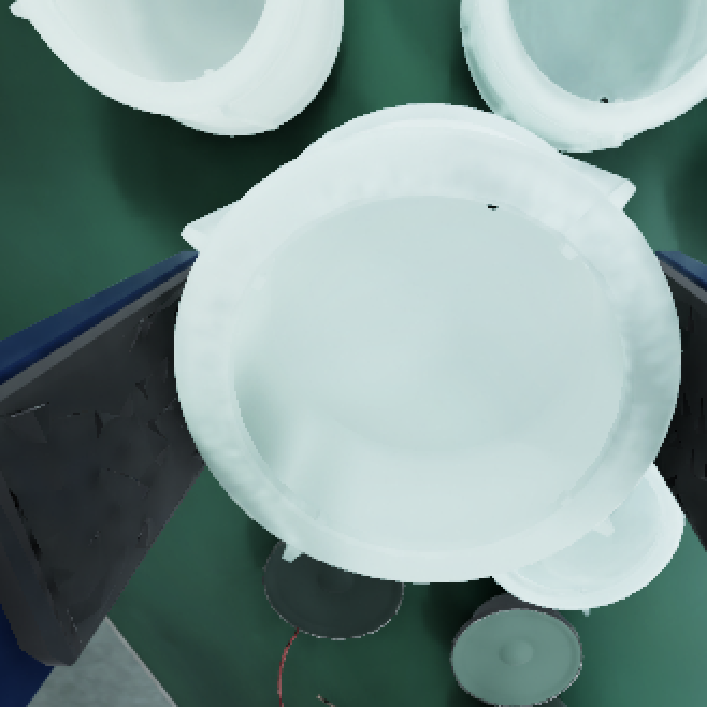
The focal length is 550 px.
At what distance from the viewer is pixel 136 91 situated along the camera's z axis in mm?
138

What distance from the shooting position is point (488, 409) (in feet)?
0.34

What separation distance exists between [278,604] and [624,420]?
0.17 m

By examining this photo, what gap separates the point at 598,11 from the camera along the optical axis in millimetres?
142

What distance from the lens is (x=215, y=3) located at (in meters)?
0.16

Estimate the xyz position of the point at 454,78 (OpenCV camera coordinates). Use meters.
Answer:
(0.031, -0.077, 0.161)

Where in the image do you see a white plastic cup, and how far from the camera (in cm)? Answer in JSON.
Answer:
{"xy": [366, 366], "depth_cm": 10.3}

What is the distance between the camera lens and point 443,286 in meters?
0.10

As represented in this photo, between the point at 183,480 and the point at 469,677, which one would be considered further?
the point at 469,677

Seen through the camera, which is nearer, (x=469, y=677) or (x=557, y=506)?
(x=557, y=506)

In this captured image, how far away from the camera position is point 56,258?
20.0cm

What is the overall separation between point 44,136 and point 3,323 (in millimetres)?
64

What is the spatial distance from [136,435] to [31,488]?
0.051 ft

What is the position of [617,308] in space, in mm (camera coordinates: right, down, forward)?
(31, -5, 59)

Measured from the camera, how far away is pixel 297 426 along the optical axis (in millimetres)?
98

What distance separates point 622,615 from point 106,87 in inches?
9.63

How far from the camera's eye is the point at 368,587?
0.20 metres

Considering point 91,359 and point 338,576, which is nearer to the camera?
point 91,359
